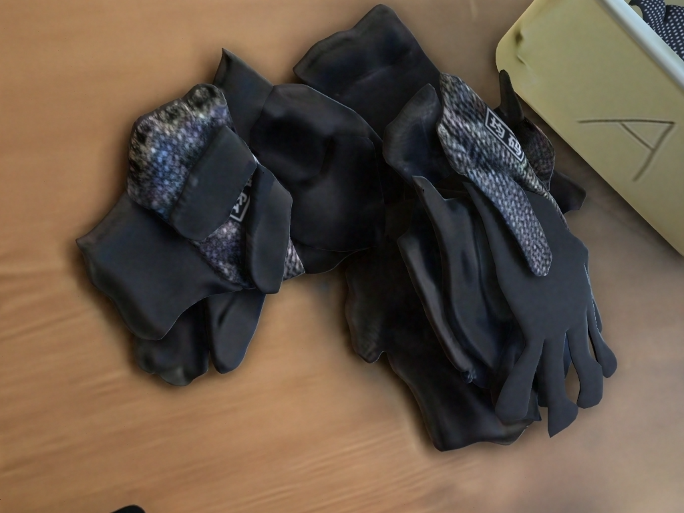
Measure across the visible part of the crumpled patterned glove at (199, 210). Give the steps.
Physical span ≈ 12.4 cm
Endpoints: (91, 283), (264, 167)
Span in pixels = √((264 - 91)² + (283 - 167)²) = 208 px
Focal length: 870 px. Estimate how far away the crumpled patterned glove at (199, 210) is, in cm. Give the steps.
Depth = focal length × physical span / span in pixels = 870 × 12.4 / 208 = 51.9 cm
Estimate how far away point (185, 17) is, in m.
0.57
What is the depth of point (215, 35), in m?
0.57
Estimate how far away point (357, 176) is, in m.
0.55
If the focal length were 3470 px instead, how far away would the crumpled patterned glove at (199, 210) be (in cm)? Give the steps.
Depth = focal length × physical span / span in pixels = 3470 × 12.4 / 208 = 206.9 cm
